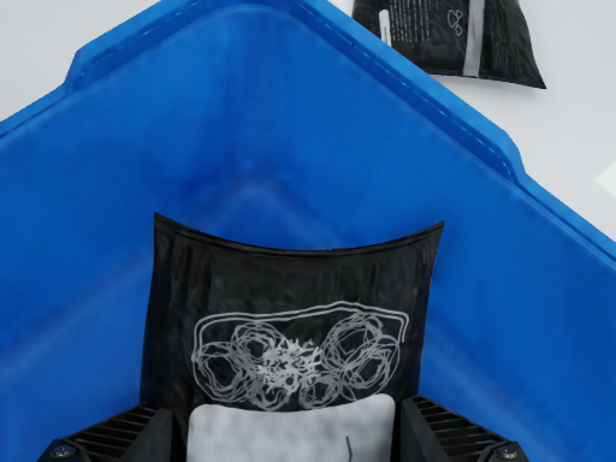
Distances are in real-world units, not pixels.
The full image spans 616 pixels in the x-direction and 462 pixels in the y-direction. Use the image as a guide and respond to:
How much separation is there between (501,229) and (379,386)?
64 millimetres

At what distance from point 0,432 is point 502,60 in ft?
0.85

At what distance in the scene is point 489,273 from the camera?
0.19 meters

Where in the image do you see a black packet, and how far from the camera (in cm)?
(278, 353), 15.9 cm

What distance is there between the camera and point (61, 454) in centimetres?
13.3

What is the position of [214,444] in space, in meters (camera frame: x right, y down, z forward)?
(-0.025, 0.058, 0.157)

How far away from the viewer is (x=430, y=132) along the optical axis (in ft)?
0.61

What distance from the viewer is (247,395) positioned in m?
0.16

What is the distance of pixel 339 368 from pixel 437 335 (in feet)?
0.23

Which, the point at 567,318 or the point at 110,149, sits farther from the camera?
the point at 110,149

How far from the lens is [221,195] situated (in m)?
0.24

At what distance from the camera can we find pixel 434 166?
0.19 metres

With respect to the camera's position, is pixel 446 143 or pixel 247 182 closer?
pixel 446 143

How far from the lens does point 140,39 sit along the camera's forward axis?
19.2cm

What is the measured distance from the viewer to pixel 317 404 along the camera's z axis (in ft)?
0.52

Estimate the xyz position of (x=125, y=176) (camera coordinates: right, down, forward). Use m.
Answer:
(-0.067, -0.020, 0.212)

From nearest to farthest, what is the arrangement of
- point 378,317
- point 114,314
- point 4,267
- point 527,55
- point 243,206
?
point 378,317 < point 4,267 < point 114,314 < point 243,206 < point 527,55

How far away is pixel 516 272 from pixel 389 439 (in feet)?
0.22
